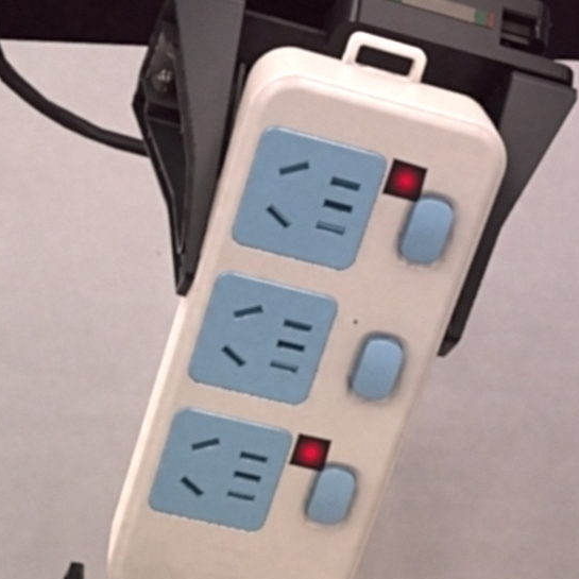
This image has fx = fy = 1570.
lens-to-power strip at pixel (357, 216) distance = 416 mm
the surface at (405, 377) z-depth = 436 mm
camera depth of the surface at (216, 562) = 454 mm
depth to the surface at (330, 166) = 410 mm
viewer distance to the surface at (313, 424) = 439 mm
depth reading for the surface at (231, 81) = 428 mm
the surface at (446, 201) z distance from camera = 419 mm
